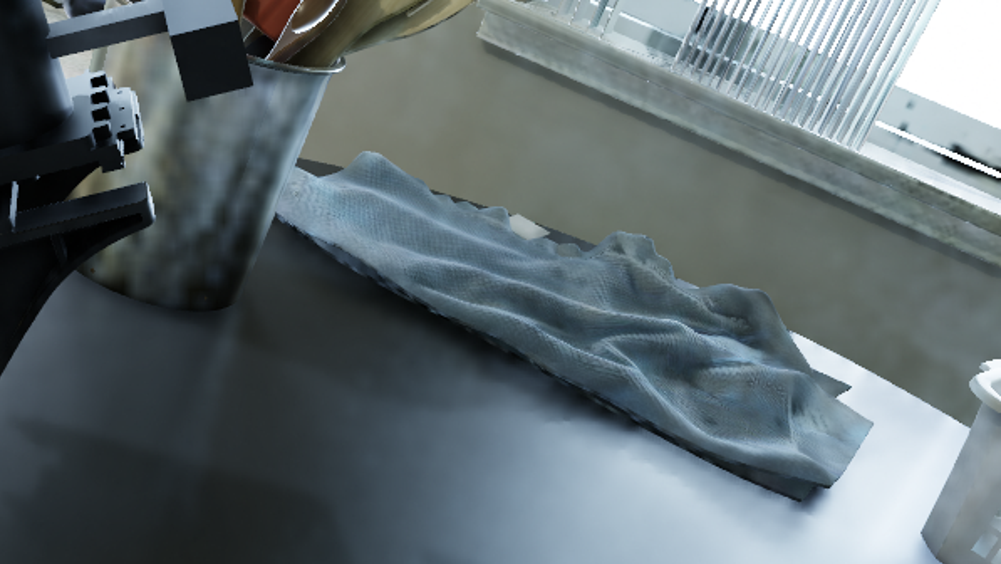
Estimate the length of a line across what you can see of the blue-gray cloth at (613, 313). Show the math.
Real size ≈ 44.1 cm
Edges: (341, 171), (861, 443)
Size in pixels = √((861 - 341)² + (443 - 171)²) = 587 px
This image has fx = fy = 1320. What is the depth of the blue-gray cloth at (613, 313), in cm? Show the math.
Depth = focal length · real size / size in pixels = 1320 · 44.1 / 587 = 99.2 cm
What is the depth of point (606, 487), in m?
0.77
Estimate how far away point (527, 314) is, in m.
0.93
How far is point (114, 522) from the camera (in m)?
0.56
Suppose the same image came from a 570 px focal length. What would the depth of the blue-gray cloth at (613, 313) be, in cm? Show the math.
Depth = focal length · real size / size in pixels = 570 · 44.1 / 587 = 42.8 cm
